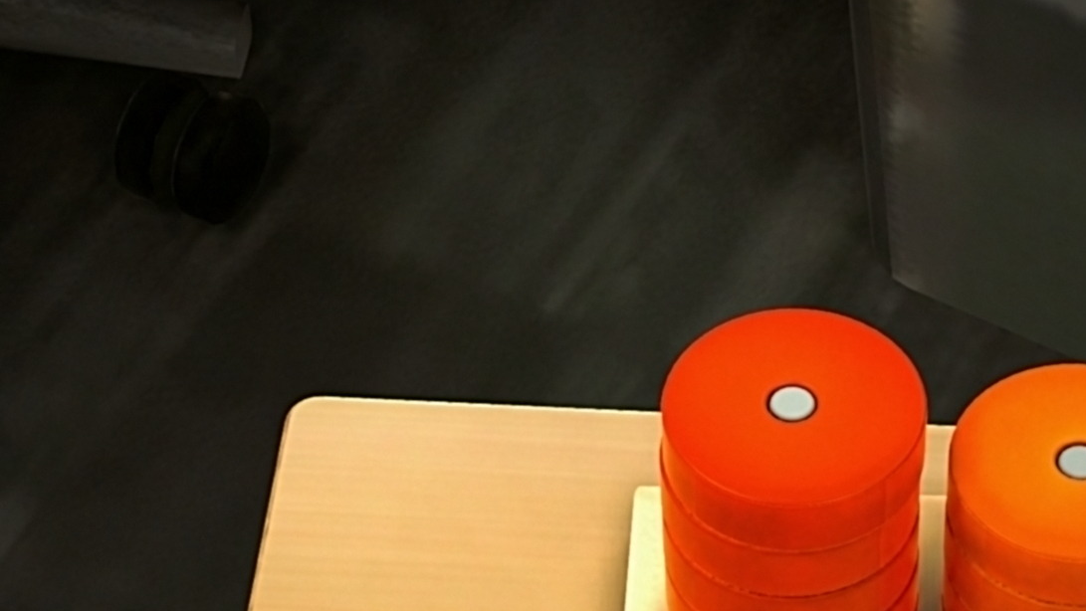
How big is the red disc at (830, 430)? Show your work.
Actual span ≈ 3.7 cm
Endpoints: (662, 430), (926, 430)
Span in pixels = 926 - 662 = 264 px
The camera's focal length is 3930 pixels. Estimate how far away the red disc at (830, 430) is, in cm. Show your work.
Distance from the camera = focal length * actual span / span in pixels = 3930 * 3.7 / 264 = 55.1 cm
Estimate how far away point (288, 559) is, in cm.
61.8
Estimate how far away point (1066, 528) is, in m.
0.549
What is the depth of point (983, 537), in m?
0.552
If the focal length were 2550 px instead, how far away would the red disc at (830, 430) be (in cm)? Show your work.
Distance from the camera = focal length * actual span / span in pixels = 2550 * 3.7 / 264 = 35.7 cm
